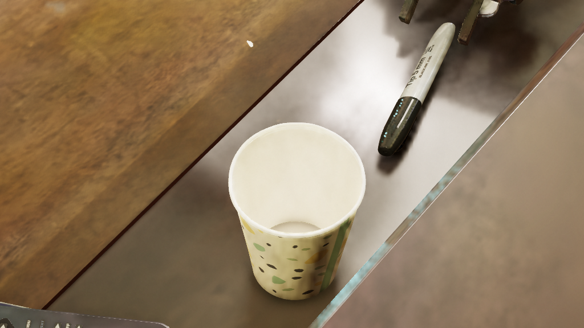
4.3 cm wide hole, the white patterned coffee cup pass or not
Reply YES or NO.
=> NO.
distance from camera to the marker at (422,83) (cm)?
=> ~102.2 cm.
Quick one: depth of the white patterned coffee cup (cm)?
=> ~93.7 cm.
